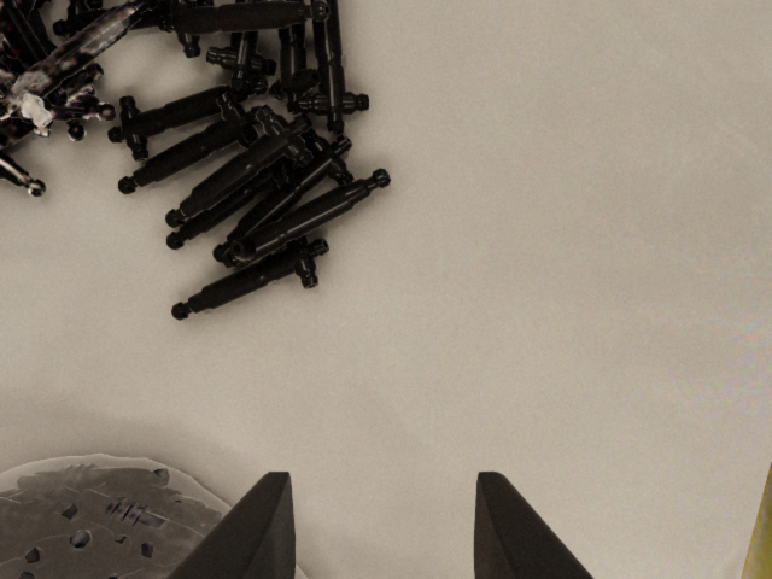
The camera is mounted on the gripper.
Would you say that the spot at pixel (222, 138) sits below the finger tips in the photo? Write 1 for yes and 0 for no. 0
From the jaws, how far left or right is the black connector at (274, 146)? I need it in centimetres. Left 3.4 centimetres
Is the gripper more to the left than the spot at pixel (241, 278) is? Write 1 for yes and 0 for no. 0
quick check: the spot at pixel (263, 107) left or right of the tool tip Left
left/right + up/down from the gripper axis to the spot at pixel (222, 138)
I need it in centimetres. Left 5.2 centimetres, down 1.0 centimetres
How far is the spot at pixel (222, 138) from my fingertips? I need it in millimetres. 186 millimetres
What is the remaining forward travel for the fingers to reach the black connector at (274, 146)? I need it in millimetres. 162 millimetres
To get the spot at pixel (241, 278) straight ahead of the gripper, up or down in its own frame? Down
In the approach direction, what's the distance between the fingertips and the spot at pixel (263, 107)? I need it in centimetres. 16.5 centimetres
